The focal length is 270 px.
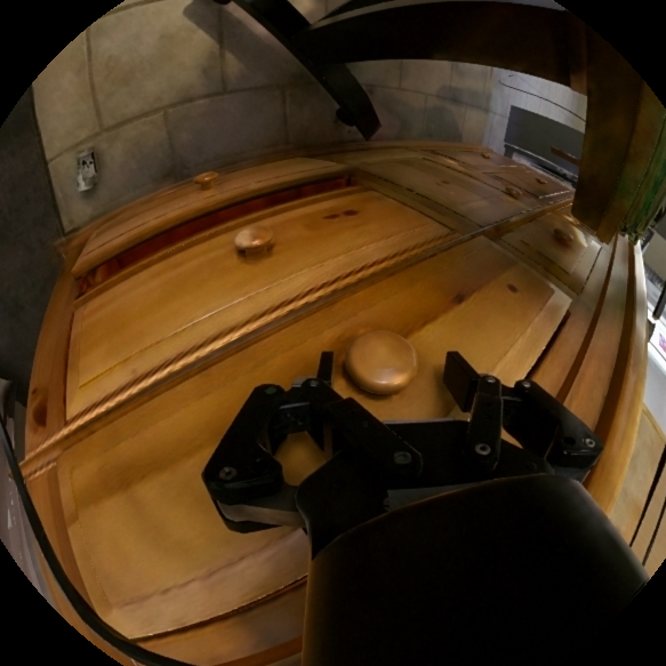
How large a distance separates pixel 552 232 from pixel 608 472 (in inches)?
18.58

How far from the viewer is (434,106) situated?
78.1cm

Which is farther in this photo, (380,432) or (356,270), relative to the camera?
(356,270)

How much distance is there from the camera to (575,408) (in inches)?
6.01

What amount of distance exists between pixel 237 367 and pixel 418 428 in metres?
0.136

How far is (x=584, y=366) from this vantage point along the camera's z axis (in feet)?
0.588

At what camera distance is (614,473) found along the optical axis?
0.089 m

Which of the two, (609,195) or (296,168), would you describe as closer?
(609,195)

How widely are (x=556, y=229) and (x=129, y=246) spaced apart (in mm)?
718

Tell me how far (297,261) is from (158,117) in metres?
0.572

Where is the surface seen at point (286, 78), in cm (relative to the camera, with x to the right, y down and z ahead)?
(-12.9, -67.5, 49.4)

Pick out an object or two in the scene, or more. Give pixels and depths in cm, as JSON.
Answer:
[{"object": "drawer", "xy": [114, 345], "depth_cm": 21.6}]

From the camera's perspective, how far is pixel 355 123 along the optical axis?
59.2cm

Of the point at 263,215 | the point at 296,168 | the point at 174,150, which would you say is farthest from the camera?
the point at 174,150

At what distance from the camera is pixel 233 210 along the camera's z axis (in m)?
0.566

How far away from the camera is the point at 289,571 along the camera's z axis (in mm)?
102

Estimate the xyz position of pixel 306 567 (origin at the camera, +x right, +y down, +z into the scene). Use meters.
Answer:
(-0.014, 0.121, 0.104)

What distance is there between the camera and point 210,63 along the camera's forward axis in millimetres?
370
